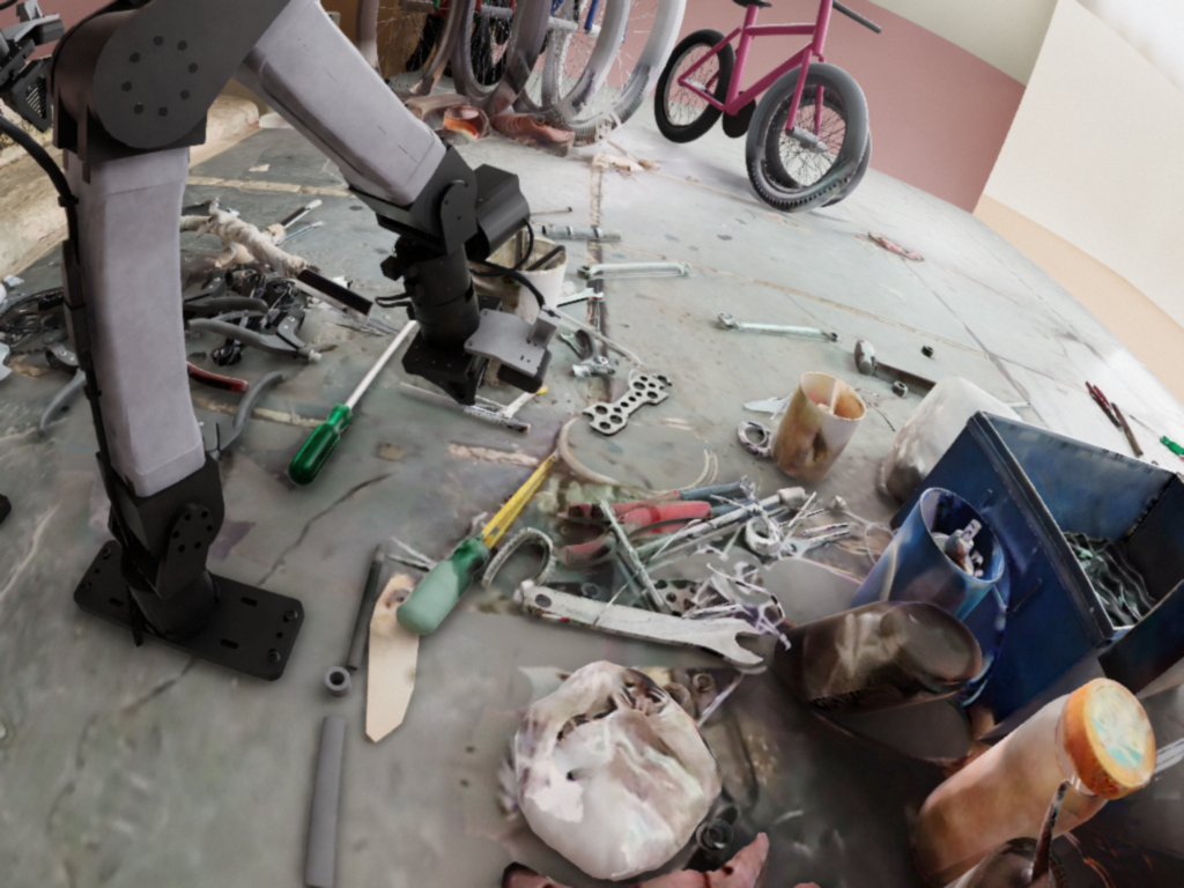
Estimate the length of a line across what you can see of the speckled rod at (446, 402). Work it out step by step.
Real size ≈ 15.4 cm
Edge pixels: (398, 387), (529, 429)
Apparent size = √((529 − 398)² + (429 − 387)²) = 138 px
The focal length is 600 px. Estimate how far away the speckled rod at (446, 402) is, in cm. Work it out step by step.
Distance from the camera = focal length × real size ÷ apparent size = 600 × 15.4 ÷ 138 = 67.0 cm
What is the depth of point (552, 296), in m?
0.642
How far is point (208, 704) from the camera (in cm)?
34.3
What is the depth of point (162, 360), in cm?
26.7
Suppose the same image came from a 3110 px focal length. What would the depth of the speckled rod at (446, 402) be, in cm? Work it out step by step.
Distance from the camera = focal length × real size ÷ apparent size = 3110 × 15.4 ÷ 138 = 347.1 cm
